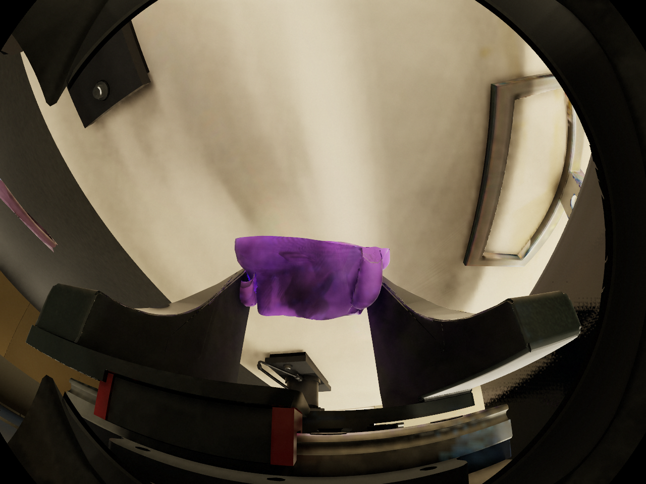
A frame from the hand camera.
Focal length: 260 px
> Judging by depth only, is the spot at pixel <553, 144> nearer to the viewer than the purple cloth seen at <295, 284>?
No
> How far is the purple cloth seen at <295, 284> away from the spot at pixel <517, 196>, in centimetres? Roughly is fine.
About 24 cm
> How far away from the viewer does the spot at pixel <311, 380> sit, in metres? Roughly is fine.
About 0.44 m
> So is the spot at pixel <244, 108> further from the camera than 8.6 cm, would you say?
Yes
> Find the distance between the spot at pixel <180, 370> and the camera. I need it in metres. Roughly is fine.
About 0.06 m
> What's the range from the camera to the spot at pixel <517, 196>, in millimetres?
About 207 mm
